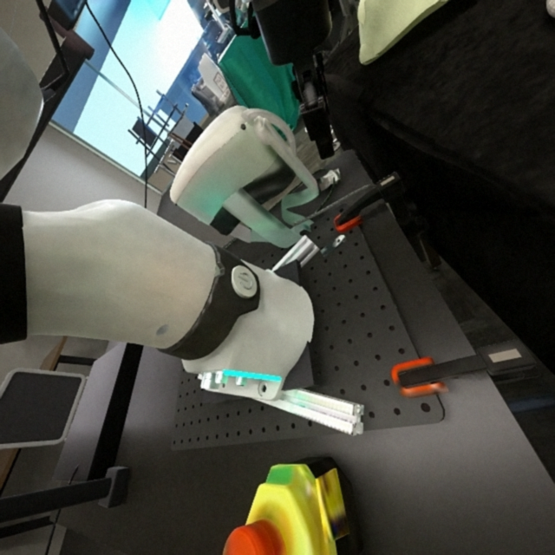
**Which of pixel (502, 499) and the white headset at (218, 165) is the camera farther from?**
the white headset at (218, 165)

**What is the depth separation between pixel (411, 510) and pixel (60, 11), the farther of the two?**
approx. 186 mm

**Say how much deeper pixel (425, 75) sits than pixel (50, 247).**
approx. 142 mm

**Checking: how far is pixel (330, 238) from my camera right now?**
approx. 350 mm

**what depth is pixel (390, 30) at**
approx. 292 mm

